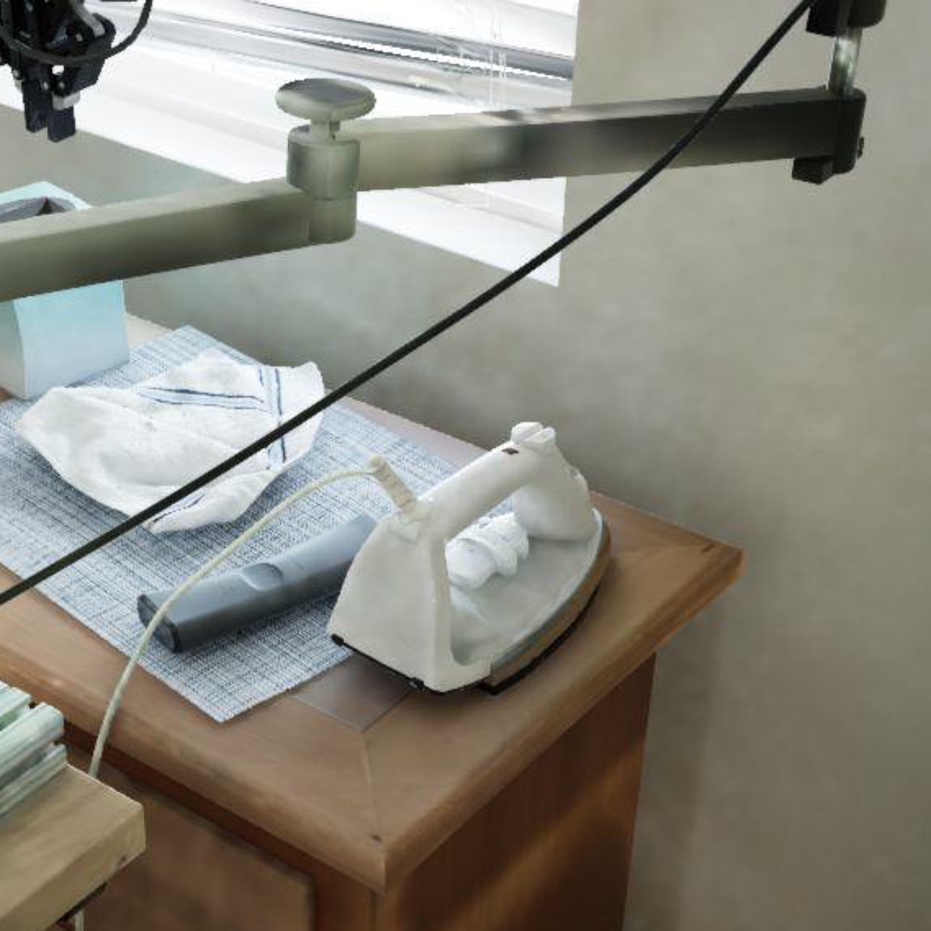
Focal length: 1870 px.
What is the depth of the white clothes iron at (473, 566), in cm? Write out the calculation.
Actual span ≈ 17.0 cm
Endpoints: (442, 695), (504, 443)
Span in pixels = sqrt((504 - 442)^2 + (695 - 443)^2) = 260 px
Depth = focal length * actual span / span in pixels = 1870 * 17.0 / 260 = 122.3 cm
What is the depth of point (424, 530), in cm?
113.8
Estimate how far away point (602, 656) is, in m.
1.236
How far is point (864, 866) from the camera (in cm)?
150.6
